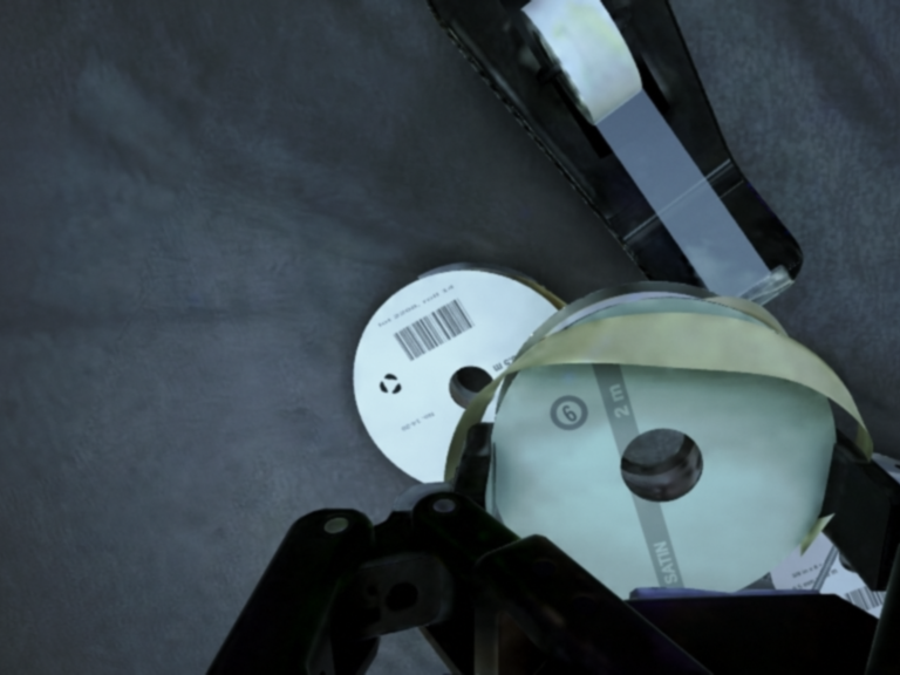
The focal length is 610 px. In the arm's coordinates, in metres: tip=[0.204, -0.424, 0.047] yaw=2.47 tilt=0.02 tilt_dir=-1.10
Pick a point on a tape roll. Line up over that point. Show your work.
Tape roll: at (602, 83)
Where the gripper would land: (609, 339)
Offset right in the image ≈ -0.013 m
Offset up in the image ≈ 0.097 m
Image right, in the arm's axes = (cos(yaw), sin(yaw)) = (cos(2.47), sin(2.47)) = (-0.783, 0.622)
Image up, in the arm's axes = (-sin(yaw), cos(yaw)) = (-0.622, -0.783)
Move = offset right × image right + offset up × image up = -0.013 × (-0.783, 0.622) + 0.097 × (-0.622, -0.783) = (-0.050, -0.084) m
Goal = tip + move = (0.204, -0.424) + (-0.050, -0.084) = (0.154, -0.508) m
Length of the move = √((-0.050)² + (-0.084)²) = 0.098 m
Lined up before the move (within 0.02 m)? 0.098 ≥ 0.02, so no
